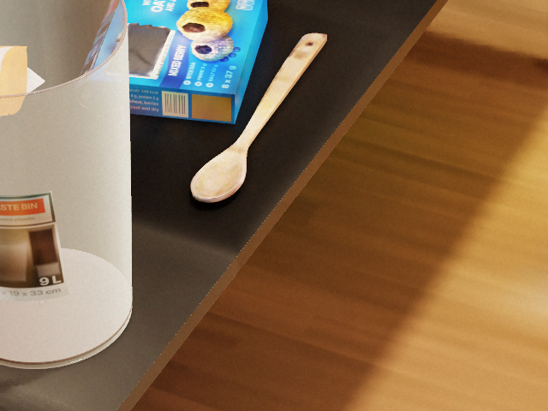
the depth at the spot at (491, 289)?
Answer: 312 cm
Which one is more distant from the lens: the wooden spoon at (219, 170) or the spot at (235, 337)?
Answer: The spot at (235, 337)
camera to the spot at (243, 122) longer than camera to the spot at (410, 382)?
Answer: No
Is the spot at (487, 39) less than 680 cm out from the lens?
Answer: Yes
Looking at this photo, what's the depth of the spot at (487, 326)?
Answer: 306 cm
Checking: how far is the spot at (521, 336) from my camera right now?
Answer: 304 cm
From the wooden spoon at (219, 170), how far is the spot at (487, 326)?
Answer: 103 cm
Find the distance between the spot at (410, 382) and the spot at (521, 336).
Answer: 18 cm
